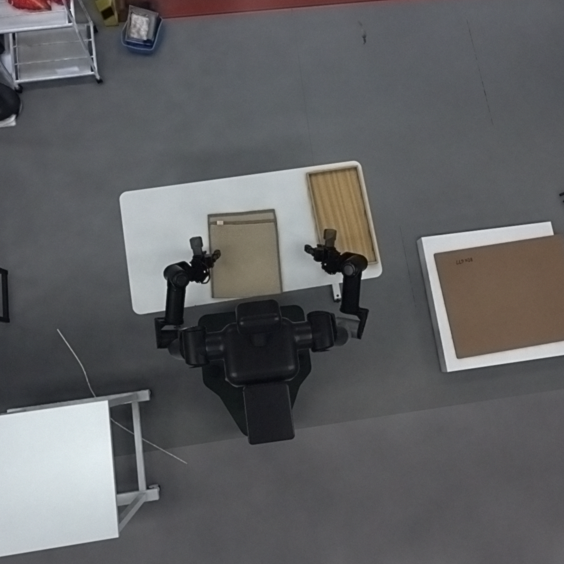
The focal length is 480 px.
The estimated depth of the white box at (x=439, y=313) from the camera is 3.01 m.
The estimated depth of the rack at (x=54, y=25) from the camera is 2.78 m.
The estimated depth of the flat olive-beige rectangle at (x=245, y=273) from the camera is 2.26 m.
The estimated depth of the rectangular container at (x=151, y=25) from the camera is 3.24 m.
